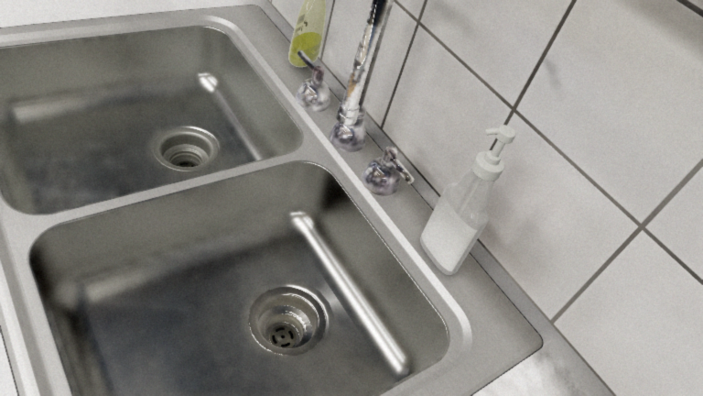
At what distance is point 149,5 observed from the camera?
1.024 metres

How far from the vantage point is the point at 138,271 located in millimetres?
775

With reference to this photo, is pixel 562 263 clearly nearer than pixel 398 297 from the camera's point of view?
Yes

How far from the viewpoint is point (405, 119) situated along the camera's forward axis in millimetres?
867

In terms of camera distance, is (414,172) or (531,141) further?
(414,172)

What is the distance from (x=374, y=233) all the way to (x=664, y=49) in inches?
16.25

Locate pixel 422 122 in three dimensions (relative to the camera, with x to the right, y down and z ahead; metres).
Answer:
(0.107, -0.114, 0.835)

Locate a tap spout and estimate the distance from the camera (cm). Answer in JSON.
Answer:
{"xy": [361, 80], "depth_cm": 56.0}

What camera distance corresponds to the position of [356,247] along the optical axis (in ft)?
2.700

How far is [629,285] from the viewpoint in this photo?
0.618 meters

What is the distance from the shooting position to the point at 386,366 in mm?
771

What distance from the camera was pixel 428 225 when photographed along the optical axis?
2.423 ft

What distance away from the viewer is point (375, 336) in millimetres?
795

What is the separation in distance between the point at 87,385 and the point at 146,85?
58.0 cm

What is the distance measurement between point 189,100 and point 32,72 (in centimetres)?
26.3

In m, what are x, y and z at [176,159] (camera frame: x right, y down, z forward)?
(-0.324, -0.070, 1.020)

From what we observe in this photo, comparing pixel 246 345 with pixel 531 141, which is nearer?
pixel 531 141

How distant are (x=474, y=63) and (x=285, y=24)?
1.633 ft

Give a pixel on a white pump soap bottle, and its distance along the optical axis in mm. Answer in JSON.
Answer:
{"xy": [459, 204], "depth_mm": 674}
